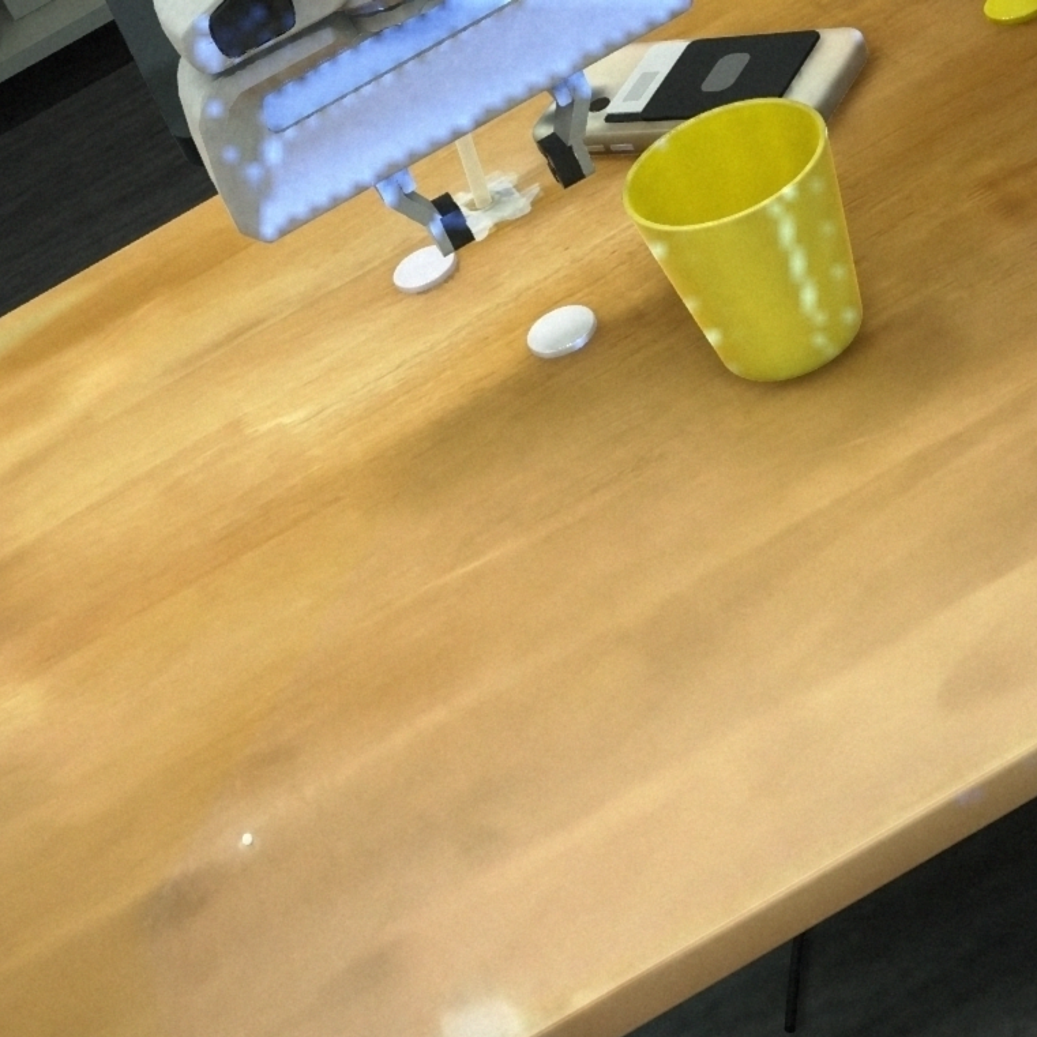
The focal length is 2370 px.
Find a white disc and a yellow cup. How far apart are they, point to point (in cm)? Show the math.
White disc: at (575, 326), depth ≈ 95.9 cm
Yellow cup: at (729, 233), depth ≈ 82.6 cm
Difference across the image ≈ 5.2 cm
Depth difference = 95.9 - 82.6 = 13.3 cm
Straight-line distance = √(difference across the image² + depth difference²) = √(5.2² + 13.3²) = 14.3 cm
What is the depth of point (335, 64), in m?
0.877
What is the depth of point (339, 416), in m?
0.987
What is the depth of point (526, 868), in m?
0.749
